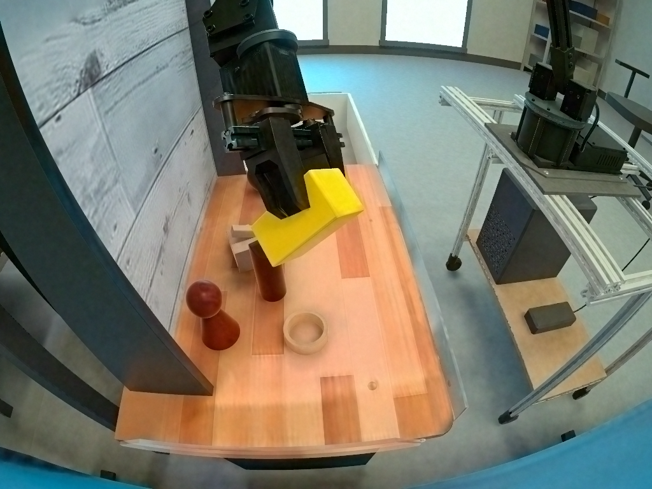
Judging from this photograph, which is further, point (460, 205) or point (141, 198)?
point (460, 205)

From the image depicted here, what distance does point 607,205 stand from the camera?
4.405 ft

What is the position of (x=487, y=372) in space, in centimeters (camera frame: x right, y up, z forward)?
(43.8, -34.7, 79.7)

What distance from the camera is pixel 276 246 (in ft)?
0.641

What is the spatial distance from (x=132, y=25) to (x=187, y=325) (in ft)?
0.921

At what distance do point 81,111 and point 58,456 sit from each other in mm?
972

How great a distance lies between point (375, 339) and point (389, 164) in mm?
1330

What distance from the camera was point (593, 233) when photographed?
30.8cm

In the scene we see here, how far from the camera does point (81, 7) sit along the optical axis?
0.134 metres

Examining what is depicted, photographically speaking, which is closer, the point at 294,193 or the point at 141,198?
the point at 294,193

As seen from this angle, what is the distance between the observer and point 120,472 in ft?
1.930

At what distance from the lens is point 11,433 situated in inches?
22.89

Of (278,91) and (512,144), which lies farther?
(512,144)

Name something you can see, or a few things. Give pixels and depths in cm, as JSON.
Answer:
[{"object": "light wooden ring", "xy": [292, 346], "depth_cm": 28.0}, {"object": "yellow block", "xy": [332, 204], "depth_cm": 16.9}]

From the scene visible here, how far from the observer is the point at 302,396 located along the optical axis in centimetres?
25.9

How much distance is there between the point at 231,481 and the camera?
2.004 feet

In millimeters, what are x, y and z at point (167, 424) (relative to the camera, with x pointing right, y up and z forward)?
(-134, -152, 234)

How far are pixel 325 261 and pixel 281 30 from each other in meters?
0.246
